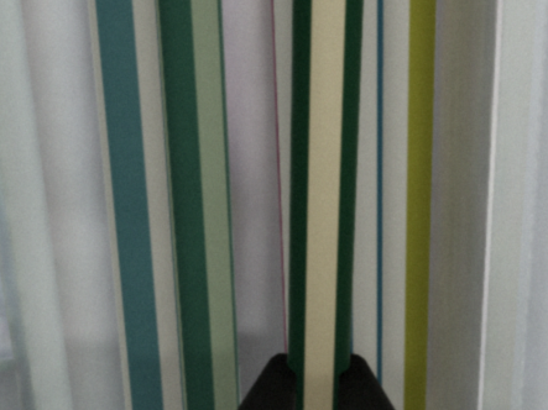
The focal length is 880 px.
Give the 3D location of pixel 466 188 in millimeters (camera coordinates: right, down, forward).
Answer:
(21, -2, 96)

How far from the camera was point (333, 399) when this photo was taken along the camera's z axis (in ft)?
0.346

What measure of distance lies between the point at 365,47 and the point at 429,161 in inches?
0.67

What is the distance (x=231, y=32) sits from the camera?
4.07 inches

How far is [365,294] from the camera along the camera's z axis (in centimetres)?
11.1

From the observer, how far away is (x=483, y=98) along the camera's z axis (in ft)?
0.289

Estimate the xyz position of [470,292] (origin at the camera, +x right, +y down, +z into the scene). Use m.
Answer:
(0.022, 0.010, 0.098)

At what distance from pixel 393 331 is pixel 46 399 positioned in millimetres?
43

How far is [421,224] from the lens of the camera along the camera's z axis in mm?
108

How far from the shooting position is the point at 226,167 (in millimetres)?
104

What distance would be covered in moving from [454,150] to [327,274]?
2.0cm

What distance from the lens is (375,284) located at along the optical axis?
11.1 centimetres

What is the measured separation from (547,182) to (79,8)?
2.26 inches

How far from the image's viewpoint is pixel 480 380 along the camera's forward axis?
0.099 meters

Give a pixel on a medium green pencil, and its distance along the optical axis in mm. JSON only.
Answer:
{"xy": [187, 31], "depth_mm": 96}
